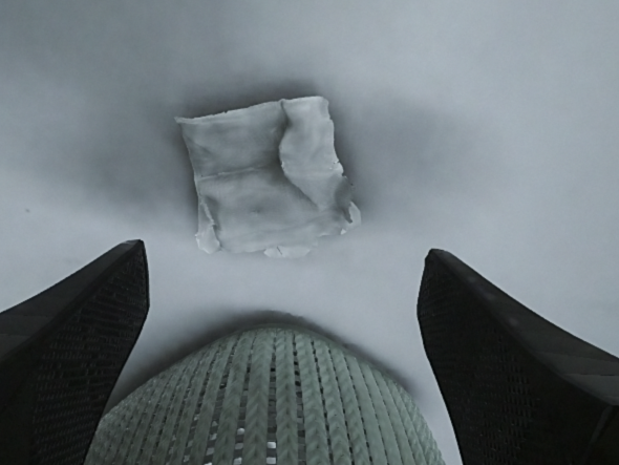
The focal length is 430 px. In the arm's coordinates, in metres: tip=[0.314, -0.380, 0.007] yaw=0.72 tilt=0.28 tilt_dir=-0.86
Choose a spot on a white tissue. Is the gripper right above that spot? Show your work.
White tissue: pixel (252, 178)
Where the gripper would land: (287, 205)
Gap right in the image ≈ -0.012 m
Gap up in the image ≈ 0.008 m
Image right, in the arm's axes = (cos(yaw), sin(yaw)) = (cos(0.72), sin(0.72)) = (0.752, 0.659)
Image up, in the arm's axes = (-sin(yaw), cos(yaw)) = (-0.659, 0.752)
Move = gap right * image right + gap up * image up = -0.012 * (0.752, 0.659) + 0.008 * (-0.659, 0.752) = (-0.014, -0.002) m
New position = tip + move = (0.314, -0.380) + (-0.014, -0.002) = (0.300, -0.382) m
Distance to move = sqrt((-0.014)^2 + (-0.002)^2) = 0.014 m
Lined up (within 0.02 m)? 0.014 < 0.02, so yes
